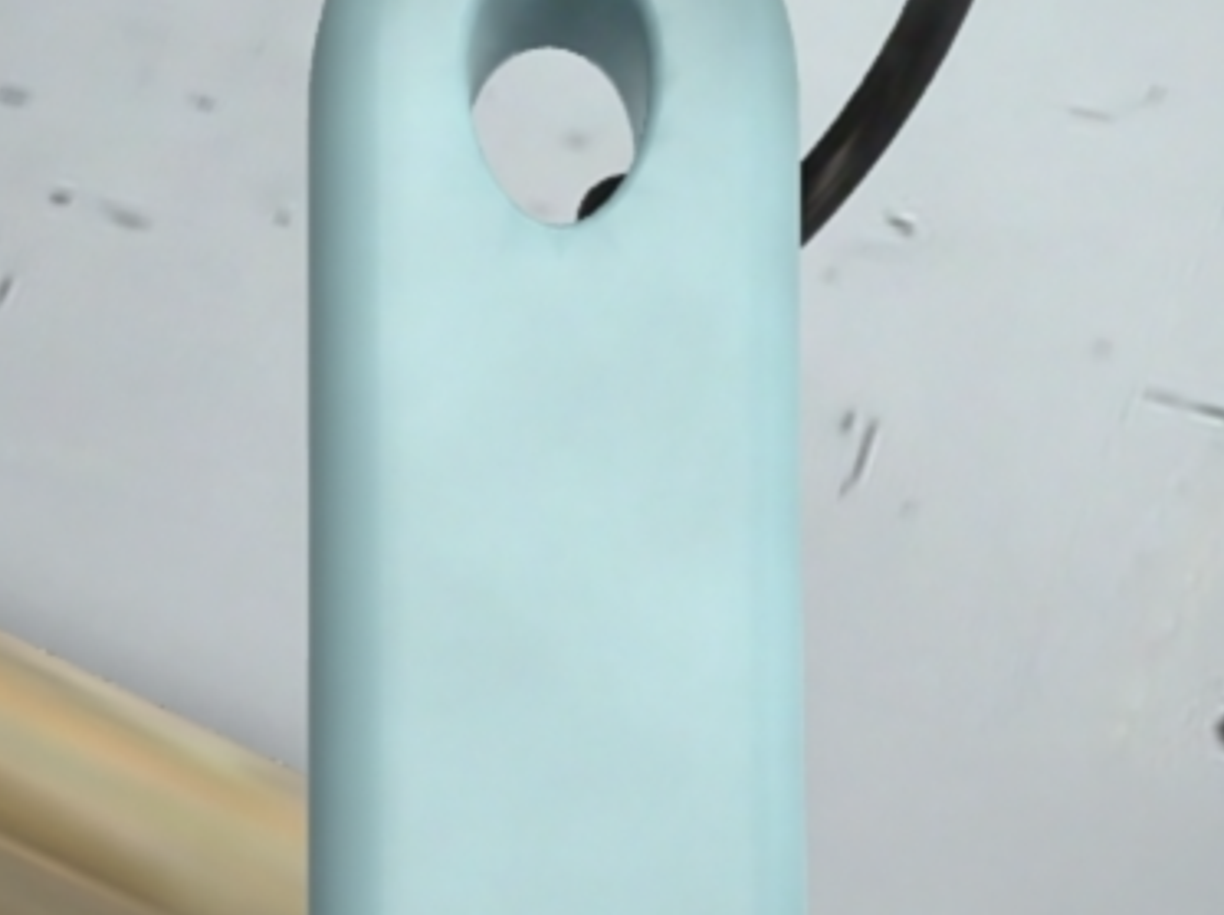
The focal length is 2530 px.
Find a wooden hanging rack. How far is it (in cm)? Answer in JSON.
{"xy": [31, 860], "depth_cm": 42.0}
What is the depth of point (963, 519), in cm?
47.7
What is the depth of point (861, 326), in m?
0.50
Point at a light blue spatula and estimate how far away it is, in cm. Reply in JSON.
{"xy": [631, 844], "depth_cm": 10.2}
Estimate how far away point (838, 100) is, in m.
0.53
